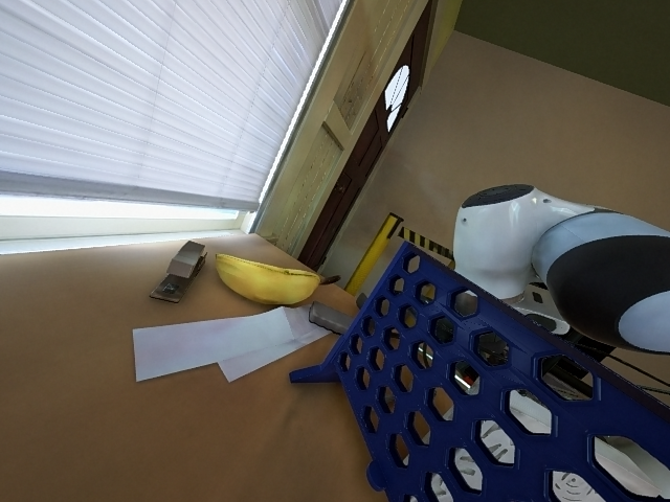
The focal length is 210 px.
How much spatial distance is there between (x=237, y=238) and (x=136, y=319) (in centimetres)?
36.8

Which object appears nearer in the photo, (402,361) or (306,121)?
(402,361)

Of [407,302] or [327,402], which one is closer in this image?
[407,302]

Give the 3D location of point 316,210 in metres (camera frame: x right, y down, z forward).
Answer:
(-0.104, -0.229, 1.197)

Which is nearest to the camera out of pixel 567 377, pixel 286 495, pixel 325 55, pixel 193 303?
pixel 286 495

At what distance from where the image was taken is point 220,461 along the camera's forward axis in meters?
0.190

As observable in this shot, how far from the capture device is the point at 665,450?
0.310 ft

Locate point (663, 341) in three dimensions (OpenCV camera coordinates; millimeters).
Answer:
(240, 66, 154)

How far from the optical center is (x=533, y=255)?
0.255m

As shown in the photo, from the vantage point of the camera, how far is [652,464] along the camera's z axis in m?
0.440

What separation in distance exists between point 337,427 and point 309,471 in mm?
61

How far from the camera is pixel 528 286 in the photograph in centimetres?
30.2

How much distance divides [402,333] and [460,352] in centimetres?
5.8

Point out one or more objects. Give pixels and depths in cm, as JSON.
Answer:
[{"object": "board wiper", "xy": [341, 323], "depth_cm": 44.4}, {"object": "paper strip", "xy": [248, 364], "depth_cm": 28.4}, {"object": "yellow banana", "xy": [241, 276], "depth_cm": 39.3}, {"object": "white paper", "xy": [165, 344], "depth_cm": 25.5}]

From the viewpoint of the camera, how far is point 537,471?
122mm

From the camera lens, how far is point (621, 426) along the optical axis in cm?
10.5

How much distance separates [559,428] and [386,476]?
0.149 metres

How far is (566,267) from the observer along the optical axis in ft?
0.626
